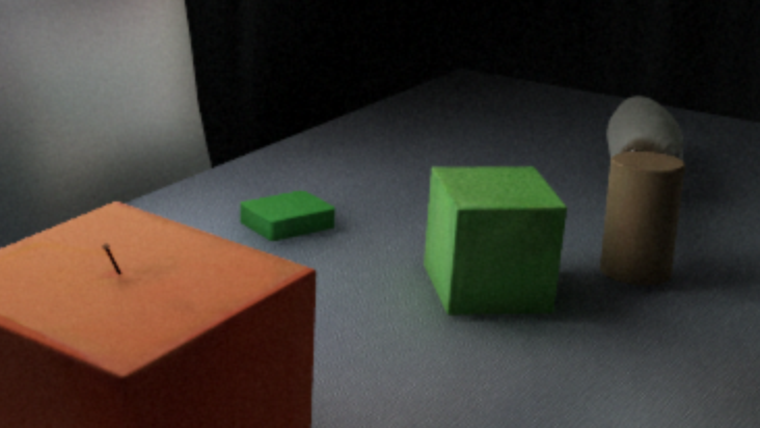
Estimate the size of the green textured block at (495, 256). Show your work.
Actual size ~ 8.2 cm
Edges: (495, 166), (495, 313)
Apparent size = 313 - 166 = 147 px
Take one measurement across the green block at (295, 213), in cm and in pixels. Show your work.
Actual size ~ 5.9 cm
Edges: (241, 224), (333, 207)
Apparent size = sqrt((333 - 241)**2 + (224 - 207)**2) = 94 px
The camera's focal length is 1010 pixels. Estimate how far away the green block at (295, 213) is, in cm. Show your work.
Depth = focal length * actual size / apparent size = 1010 * 5.9 / 94 = 63.4 cm
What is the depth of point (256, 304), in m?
0.340
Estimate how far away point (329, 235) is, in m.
0.625
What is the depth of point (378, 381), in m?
0.473
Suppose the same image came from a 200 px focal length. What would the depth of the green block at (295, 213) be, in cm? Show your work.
Depth = focal length * actual size / apparent size = 200 * 5.9 / 94 = 12.6 cm
